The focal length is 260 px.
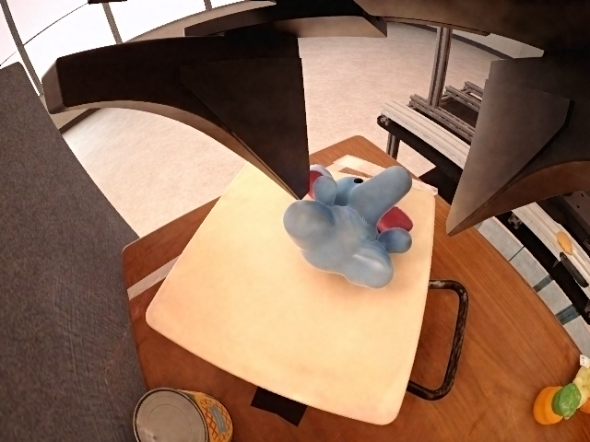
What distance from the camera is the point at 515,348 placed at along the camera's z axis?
0.538 feet

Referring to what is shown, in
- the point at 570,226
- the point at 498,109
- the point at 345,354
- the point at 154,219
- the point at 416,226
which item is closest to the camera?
the point at 498,109

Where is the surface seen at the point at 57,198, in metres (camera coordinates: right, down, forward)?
(-0.241, -0.023, 0.187)

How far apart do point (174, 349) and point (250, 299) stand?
145 millimetres

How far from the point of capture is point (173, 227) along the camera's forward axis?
0.306m

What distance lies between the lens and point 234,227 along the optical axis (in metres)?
0.165

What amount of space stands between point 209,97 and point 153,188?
62.59 inches

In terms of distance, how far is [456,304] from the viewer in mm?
206

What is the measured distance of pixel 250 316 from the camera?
0.417ft

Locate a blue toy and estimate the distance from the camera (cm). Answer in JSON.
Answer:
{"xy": [355, 219], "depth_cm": 11.8}

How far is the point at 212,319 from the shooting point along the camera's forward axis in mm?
127

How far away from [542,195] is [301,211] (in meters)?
0.082

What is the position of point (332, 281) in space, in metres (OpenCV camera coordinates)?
(0.020, 0.032, 0.134)

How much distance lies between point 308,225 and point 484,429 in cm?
23.6

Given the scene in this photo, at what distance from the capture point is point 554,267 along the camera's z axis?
0.711ft

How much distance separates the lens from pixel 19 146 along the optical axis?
135 mm

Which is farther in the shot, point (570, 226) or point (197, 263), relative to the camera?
point (570, 226)

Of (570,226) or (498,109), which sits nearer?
(498,109)
